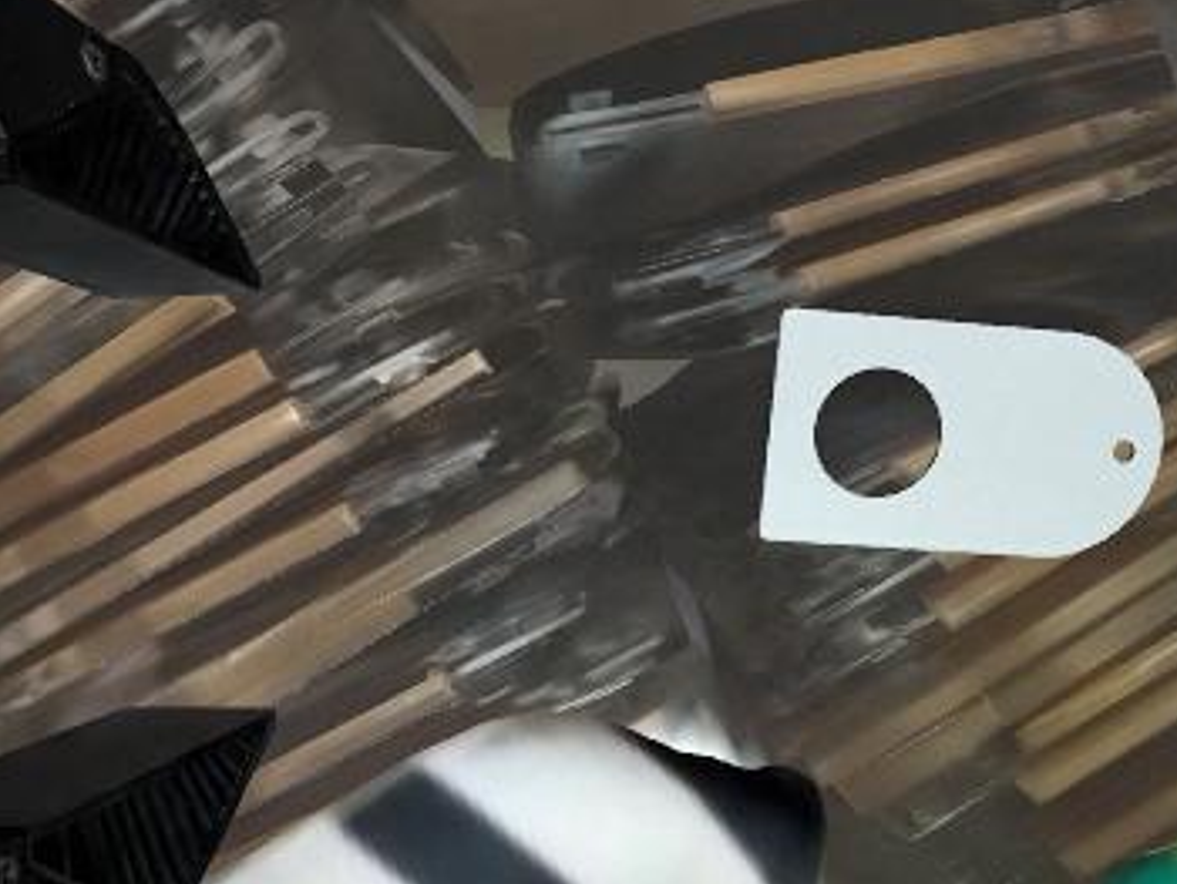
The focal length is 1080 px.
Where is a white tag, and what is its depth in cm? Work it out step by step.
Position in the image: (1027, 435)
Edge pixels: (770, 423), (1159, 456)
Apparent size = √((1159 - 770)² + (456 - 423)²) = 390 px
Real size ≈ 8.8 cm
Depth = focal length × real size / apparent size = 1080 × 8.8 / 390 = 24.4 cm
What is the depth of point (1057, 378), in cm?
23.5
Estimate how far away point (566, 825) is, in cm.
20.2
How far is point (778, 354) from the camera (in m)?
0.23
